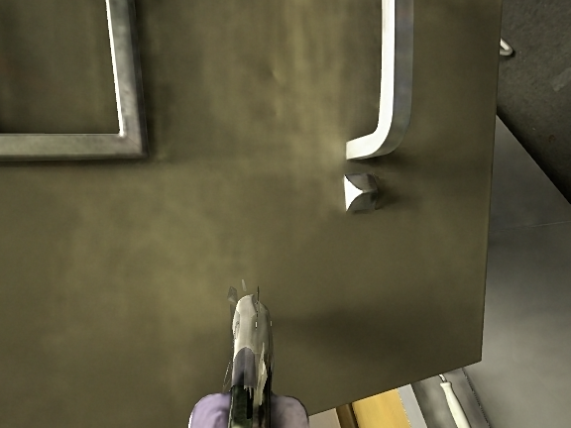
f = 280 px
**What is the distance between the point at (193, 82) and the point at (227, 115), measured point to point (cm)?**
1.7

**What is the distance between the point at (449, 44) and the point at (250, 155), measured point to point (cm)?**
11.9

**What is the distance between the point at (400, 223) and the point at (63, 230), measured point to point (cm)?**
14.9

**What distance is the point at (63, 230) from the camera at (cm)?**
9.8

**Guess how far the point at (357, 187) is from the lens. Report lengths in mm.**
130

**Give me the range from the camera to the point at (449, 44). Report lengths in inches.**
5.8

